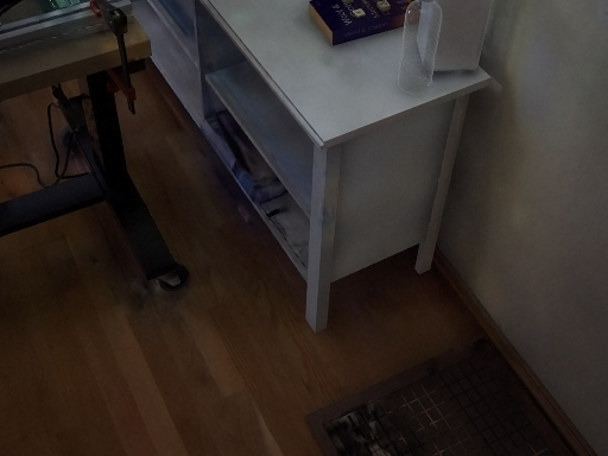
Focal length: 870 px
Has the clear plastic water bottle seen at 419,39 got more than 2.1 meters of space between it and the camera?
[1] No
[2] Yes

[1]

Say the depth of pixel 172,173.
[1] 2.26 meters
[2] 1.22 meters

[1]

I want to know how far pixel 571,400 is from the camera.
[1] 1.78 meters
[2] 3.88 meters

[1]

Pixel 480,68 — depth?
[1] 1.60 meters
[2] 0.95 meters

[1]

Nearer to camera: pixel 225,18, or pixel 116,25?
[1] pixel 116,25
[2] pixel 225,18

[1]

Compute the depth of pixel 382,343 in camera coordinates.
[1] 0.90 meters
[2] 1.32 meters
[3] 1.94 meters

[3]

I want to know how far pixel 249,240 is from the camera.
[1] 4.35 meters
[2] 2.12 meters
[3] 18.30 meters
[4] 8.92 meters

[2]

